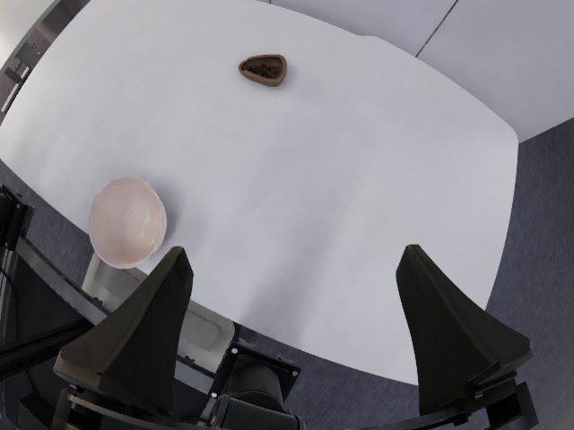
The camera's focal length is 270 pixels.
Distance from camera: which is greater, the spot at pixel [482, 120] or the spot at pixel [88, 170]?
(1) the spot at pixel [482, 120] (2) the spot at pixel [88, 170]
Answer:
1
Distance from camera: which is greater, the pink bowl at [116, 229] or the spot at pixel [181, 292]?
(1) the pink bowl at [116, 229] (2) the spot at pixel [181, 292]
Answer:
1
Q: distance between the brown pebble shaped dish at [274, 81] and the pink bowl at [116, 229]?
(1) 37.1 inches (2) 10.3 inches (3) 15.8 inches (4) 24.2 inches
Answer:
3
please estimate depth for the spot at pixel [403, 193]
(1) 18.6 inches (2) 26.6 inches
Answer:
1
